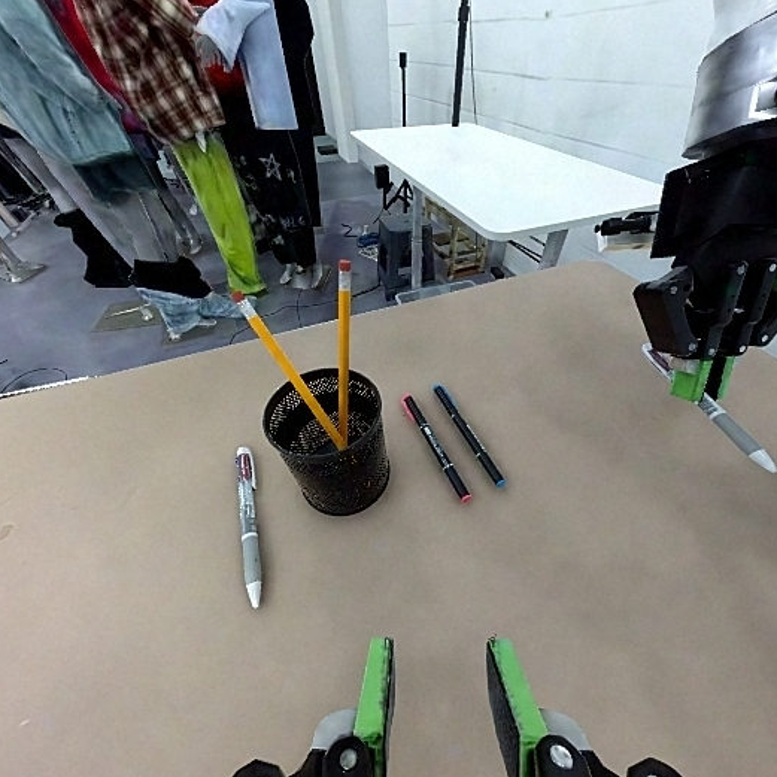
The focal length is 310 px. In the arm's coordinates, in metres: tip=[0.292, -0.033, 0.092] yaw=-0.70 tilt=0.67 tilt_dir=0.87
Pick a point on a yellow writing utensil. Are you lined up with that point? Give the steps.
Yellow writing utensil: at (343, 312)
Where the gripper would land if lowered vertically: (429, 666)
Gap right in the image ≈ -0.056 m
Gap up in the image ≈ 0.178 m
Image right, in the arm's axes = (cos(yaw), sin(yaw)) = (cos(-0.70), sin(-0.70)) = (0.765, -0.644)
Image up, in the arm's axes = (-sin(yaw), cos(yaw)) = (0.644, 0.765)
Move = gap right · image right + gap up · image up = -0.056 · (0.765, -0.644) + 0.178 · (0.644, 0.765) = (0.072, 0.172) m
Target = tip + move = (0.292, -0.033) + (0.072, 0.172) = (0.364, 0.139) m
Length of the move = √(0.072² + 0.172²) = 0.186 m
Lined up (within 0.02 m)? 0.186 ≥ 0.02, so no
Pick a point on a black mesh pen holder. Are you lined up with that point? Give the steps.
Black mesh pen holder: at (343, 491)
Where the gripper would land if lowered vertically: (429, 666)
Gap right in the image ≈ -0.063 m
Gap up in the image ≈ 0.101 m
Image right, in the arm's axes = (cos(yaw), sin(yaw)) = (cos(-0.70), sin(-0.70)) = (0.765, -0.644)
Image up, in the arm's axes = (-sin(yaw), cos(yaw)) = (0.644, 0.765)
Move = gap right · image right + gap up · image up = -0.063 · (0.765, -0.644) + 0.101 · (0.644, 0.765) = (0.017, 0.118) m
Target = tip + move = (0.292, -0.033) + (0.017, 0.118) = (0.309, 0.085) m
Length of the move = √(0.017² + 0.118²) = 0.119 m
Lined up (within 0.02 m)? 0.119 ≥ 0.02, so no
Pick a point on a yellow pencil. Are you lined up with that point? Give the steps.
Yellow pencil: at (284, 361)
Where the gripper would land if lowered vertically: (429, 666)
Gap right in the image ≈ -0.103 m
Gap up in the image ≈ 0.167 m
Image right, in the arm's axes = (cos(yaw), sin(yaw)) = (cos(-0.70), sin(-0.70)) = (0.765, -0.644)
Image up, in the arm's axes = (-sin(yaw), cos(yaw)) = (0.644, 0.765)
Move = gap right · image right + gap up · image up = -0.103 · (0.765, -0.644) + 0.167 · (0.644, 0.765) = (0.029, 0.194) m
Target = tip + move = (0.292, -0.033) + (0.029, 0.194) = (0.321, 0.161) m
Length of the move = √(0.029² + 0.194²) = 0.196 m
Lined up (within 0.02 m)? 0.196 ≥ 0.02, so no
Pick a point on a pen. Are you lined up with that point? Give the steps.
Pen: at (752, 446)
Where the gripper would land if lowered vertically: (429, 666)
Gap right in the image ≈ 0.240 m
Gap up in the image ≈ 0.123 m
Image right, in the arm's axes = (cos(yaw), sin(yaw)) = (cos(-0.70), sin(-0.70)) = (0.765, -0.644)
Image up, in the arm's axes = (-sin(yaw), cos(yaw)) = (0.644, 0.765)
Move = gap right · image right + gap up · image up = 0.240 · (0.765, -0.644) + 0.123 · (0.644, 0.765) = (0.263, -0.060) m
Target = tip + move = (0.292, -0.033) + (0.263, -0.060) = (0.555, -0.093) m
Length of the move = √(0.263² + (-0.060)²) = 0.270 m
Lined up (within 0.02 m)? 0.270 ≥ 0.02, so no
